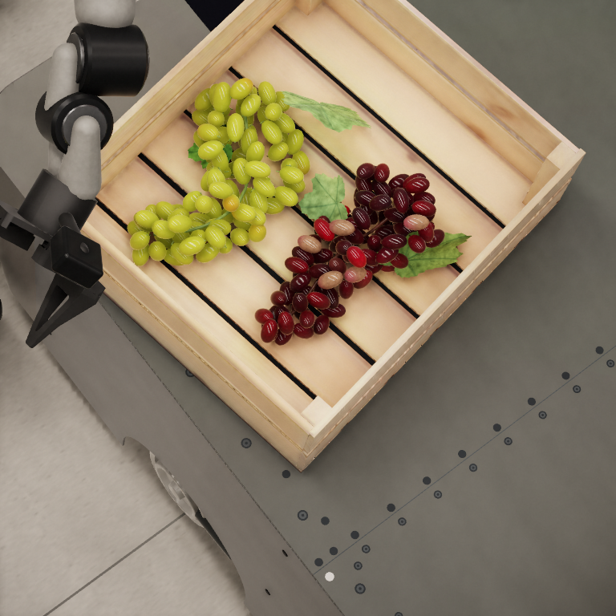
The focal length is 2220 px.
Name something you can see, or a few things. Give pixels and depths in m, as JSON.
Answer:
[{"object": "dark red grapes", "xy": [412, 241], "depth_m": 2.388}, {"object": "green grapes", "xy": [227, 128], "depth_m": 2.410}]

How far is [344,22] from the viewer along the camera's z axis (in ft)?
8.339

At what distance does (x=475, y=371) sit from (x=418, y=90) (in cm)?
33.5

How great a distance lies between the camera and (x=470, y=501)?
93.90 inches

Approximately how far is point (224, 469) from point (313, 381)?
135 millimetres

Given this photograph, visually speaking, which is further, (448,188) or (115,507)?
(115,507)

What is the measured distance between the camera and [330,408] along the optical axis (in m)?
2.253

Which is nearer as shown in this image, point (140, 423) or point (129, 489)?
point (140, 423)

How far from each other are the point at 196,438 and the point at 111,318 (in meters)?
0.160

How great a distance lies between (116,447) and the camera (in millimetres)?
2850

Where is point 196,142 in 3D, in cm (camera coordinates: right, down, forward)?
(-12.2, -18.1, 243.2)

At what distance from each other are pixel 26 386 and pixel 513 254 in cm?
72.3

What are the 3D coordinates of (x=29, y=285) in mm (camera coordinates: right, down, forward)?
(-340, -27, 2715)

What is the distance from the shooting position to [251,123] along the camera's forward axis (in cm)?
247.7

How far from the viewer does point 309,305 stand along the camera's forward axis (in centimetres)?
243.2

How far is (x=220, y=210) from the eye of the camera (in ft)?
7.995

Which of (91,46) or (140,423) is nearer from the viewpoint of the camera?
(91,46)

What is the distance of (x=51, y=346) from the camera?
2801 millimetres
